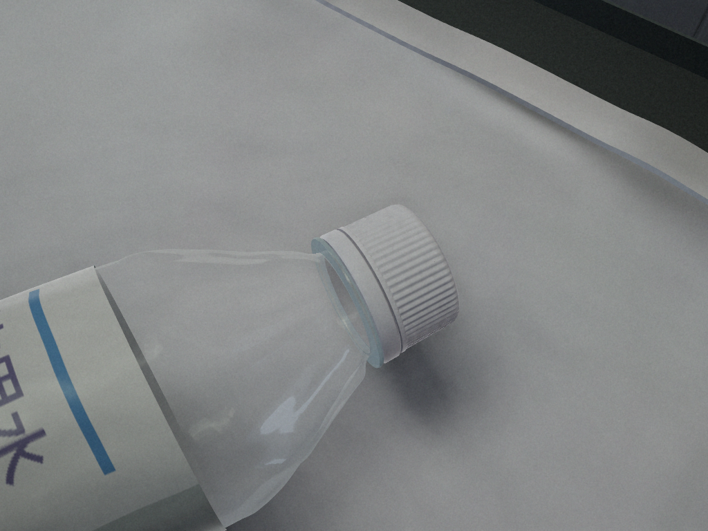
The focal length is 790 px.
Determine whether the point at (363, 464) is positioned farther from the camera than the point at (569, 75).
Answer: no
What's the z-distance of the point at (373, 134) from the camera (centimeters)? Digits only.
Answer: 24.5
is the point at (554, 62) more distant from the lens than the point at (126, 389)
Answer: yes
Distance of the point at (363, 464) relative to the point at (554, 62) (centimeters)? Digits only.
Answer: 99.4
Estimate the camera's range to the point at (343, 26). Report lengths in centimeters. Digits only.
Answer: 26.0
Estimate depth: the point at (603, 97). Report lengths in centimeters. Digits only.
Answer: 107.8
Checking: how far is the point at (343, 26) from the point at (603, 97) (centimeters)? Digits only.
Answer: 90.1
